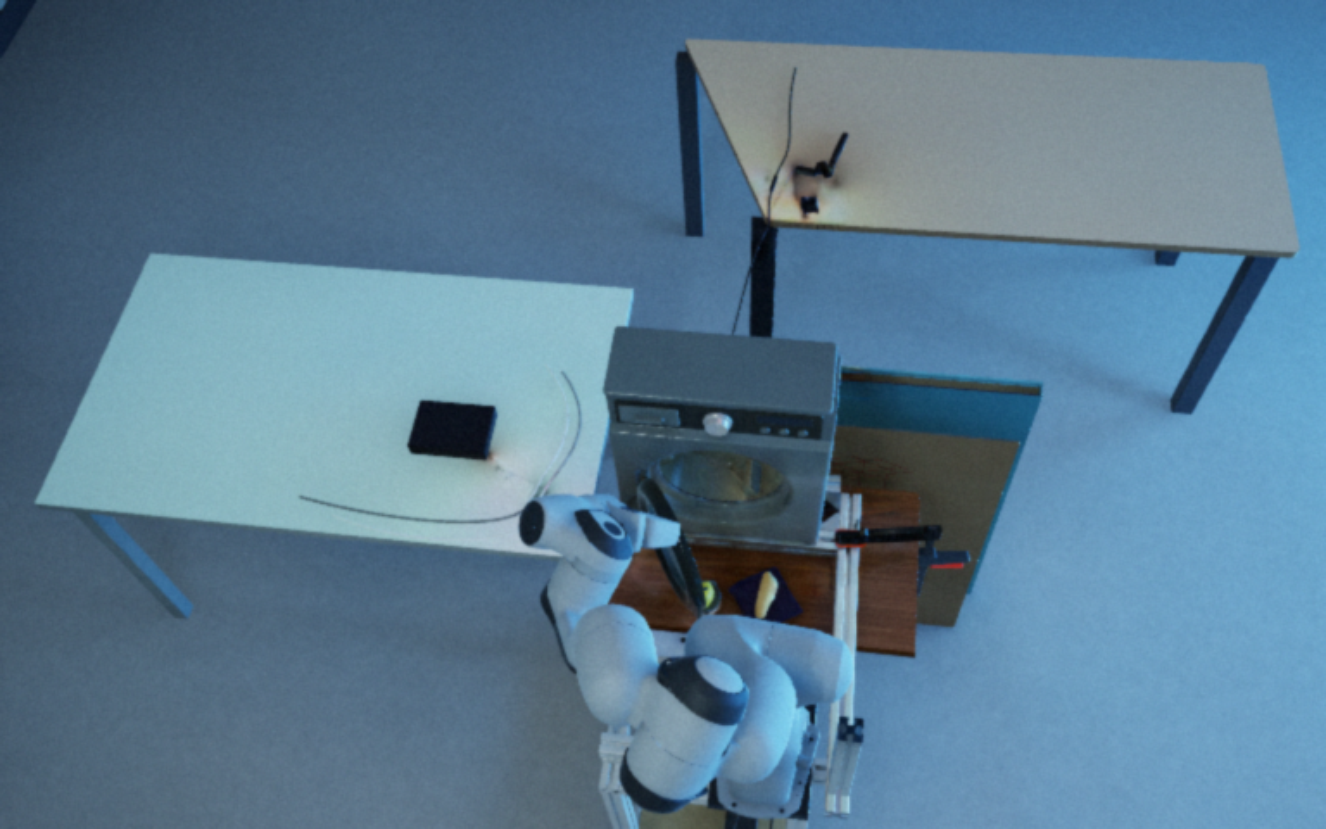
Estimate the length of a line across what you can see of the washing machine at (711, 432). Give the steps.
Physical span ≈ 38.7 cm
Endpoints: (609, 423), (833, 443)
Span in the image = sqrt((833 - 609)^2 + (443 - 423)^2) = 225 px
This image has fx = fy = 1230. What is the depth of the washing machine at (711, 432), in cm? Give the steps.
Depth = focal length * physical span / span in the image = 1230 * 38.7 / 225 = 211.6 cm
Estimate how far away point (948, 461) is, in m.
2.44
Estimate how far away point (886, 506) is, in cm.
246.6
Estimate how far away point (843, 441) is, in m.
2.43
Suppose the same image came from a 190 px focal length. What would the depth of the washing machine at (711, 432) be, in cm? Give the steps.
Depth = focal length * physical span / span in the image = 190 * 38.7 / 225 = 32.7 cm
